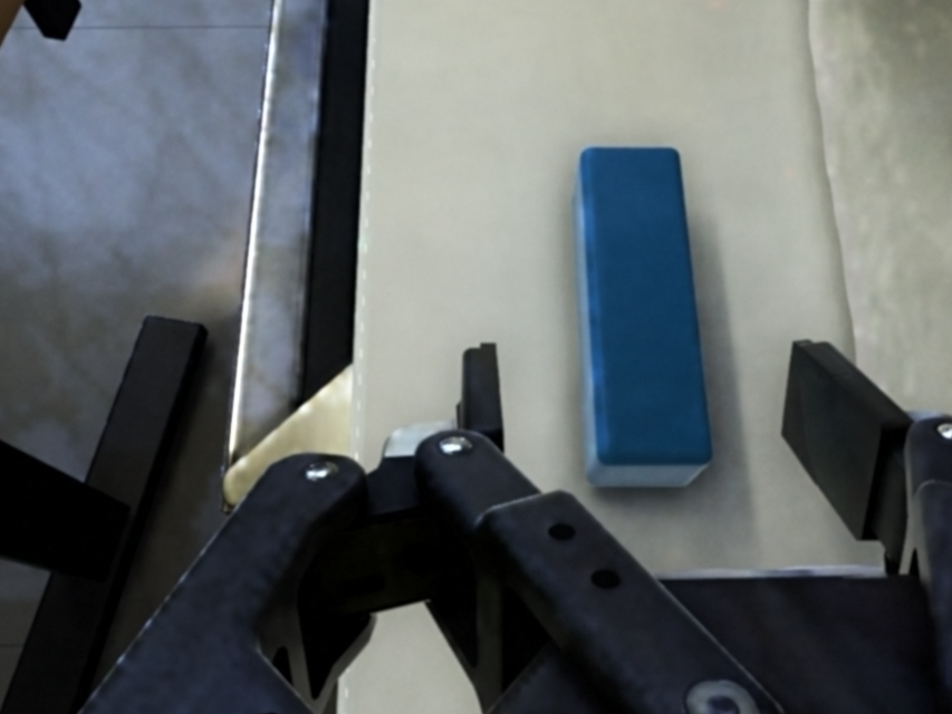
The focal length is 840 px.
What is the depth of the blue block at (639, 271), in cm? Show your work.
Physical size ≈ 7.9 cm
Opposite edges: (633, 147), (650, 486)
Apparent size = √((650 - 633)² + (486 - 147)²) = 339 px
Distance from the camera = focal length · physical size / apparent size = 840 · 7.9 / 339 = 19.6 cm
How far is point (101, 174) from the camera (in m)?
1.230
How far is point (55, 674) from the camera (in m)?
0.931
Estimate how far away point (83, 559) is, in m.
0.908
